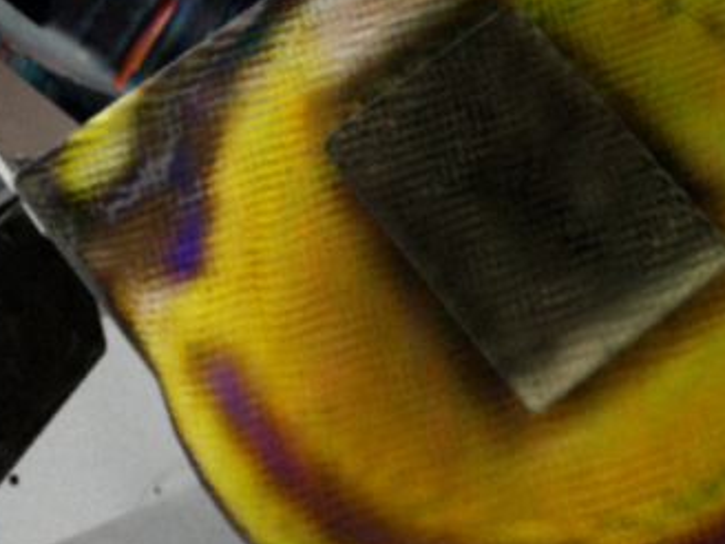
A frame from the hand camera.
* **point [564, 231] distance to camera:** 6 cm
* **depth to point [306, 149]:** 7 cm
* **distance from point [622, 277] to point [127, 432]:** 78 cm
